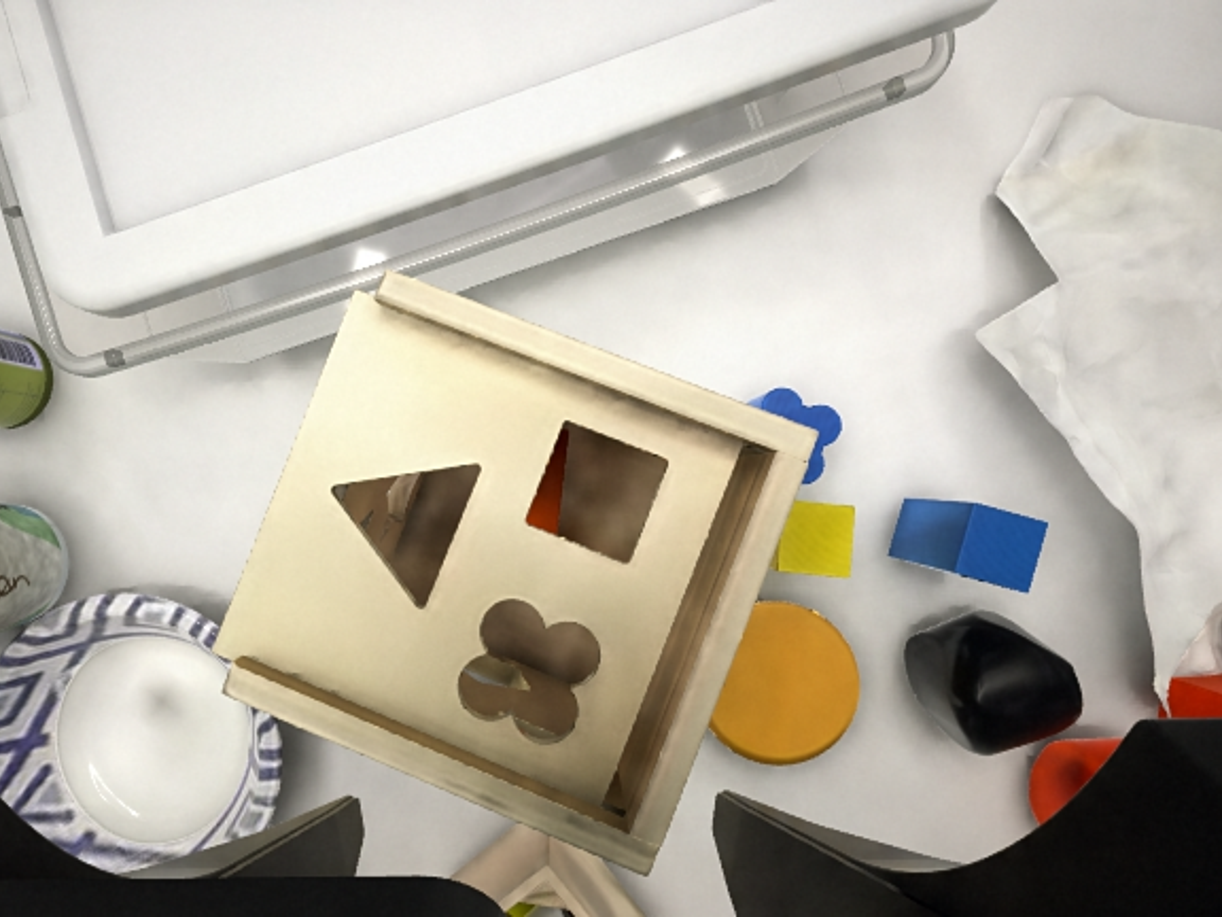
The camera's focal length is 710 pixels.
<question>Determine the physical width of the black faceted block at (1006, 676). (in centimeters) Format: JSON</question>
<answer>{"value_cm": 6.1}</answer>
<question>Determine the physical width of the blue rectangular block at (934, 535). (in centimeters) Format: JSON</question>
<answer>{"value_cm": 2.9}</answer>
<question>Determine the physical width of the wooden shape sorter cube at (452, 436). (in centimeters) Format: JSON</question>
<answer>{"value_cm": 15.0}</answer>
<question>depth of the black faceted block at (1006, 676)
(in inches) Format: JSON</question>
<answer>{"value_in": 11.3}</answer>
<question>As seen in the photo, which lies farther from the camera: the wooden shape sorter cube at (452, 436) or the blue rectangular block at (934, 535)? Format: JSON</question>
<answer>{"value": "blue rectangular block"}</answer>
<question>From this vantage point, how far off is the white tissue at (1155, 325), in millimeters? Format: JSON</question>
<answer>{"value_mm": 295}</answer>
